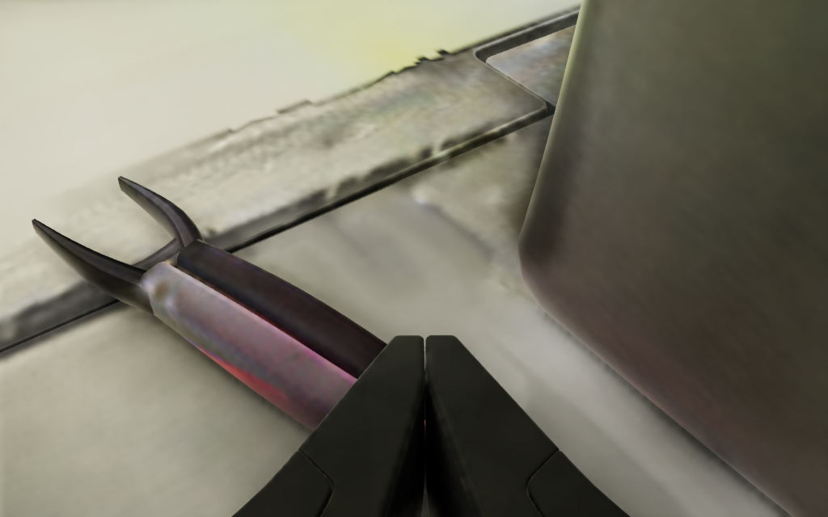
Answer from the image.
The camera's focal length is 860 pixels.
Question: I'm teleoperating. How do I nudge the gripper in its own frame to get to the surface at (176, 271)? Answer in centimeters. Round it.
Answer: 4 cm left, 0 cm up and 3 cm forward in the hand's frame.

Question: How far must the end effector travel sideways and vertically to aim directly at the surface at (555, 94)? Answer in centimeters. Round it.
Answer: Shift 3 cm right and 1 cm up.

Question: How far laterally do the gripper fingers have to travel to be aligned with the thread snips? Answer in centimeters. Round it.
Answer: About 3 cm left.

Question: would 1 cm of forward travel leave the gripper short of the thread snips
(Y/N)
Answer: Y

